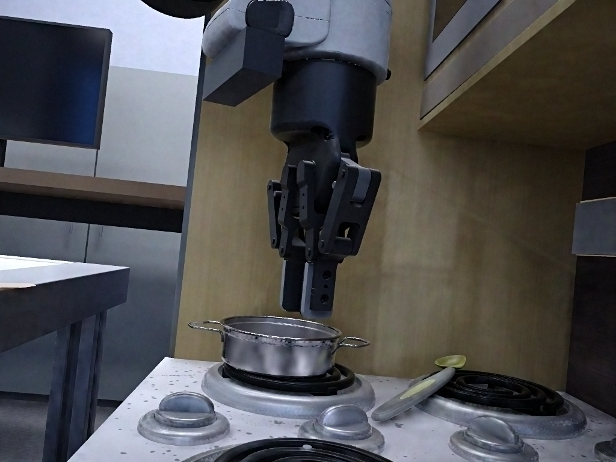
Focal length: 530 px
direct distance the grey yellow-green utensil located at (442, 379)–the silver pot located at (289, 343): 12.7 centimeters
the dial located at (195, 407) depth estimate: 31.5 centimeters
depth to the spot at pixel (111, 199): 127.6 centimeters
